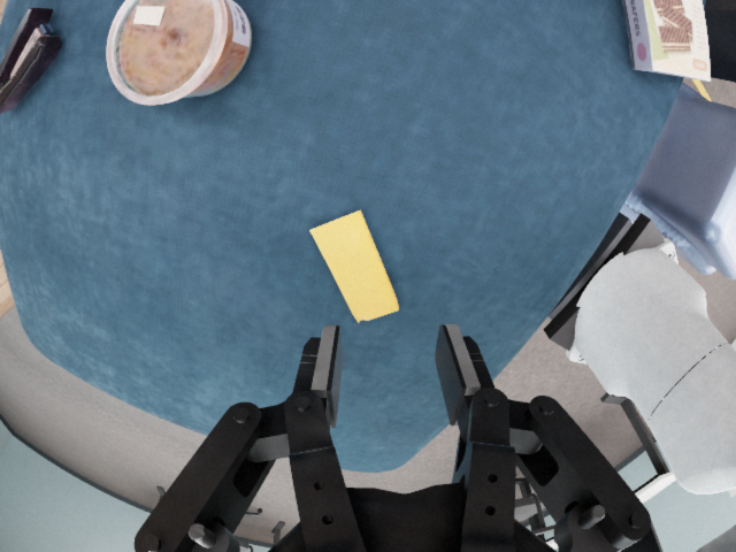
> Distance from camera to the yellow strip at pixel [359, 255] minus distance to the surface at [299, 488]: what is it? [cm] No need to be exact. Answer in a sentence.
The additional distance from the camera to the yellow strip at pixel [359, 255], beyond the surface at [299, 488], is 20 centimeters.
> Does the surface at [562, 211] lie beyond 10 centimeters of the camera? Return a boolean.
True
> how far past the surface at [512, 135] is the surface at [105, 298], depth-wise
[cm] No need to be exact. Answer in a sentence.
Depth-wise, the surface at [105, 298] exceeds the surface at [512, 135] by 7 centimeters.
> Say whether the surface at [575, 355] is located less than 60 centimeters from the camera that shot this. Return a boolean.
True
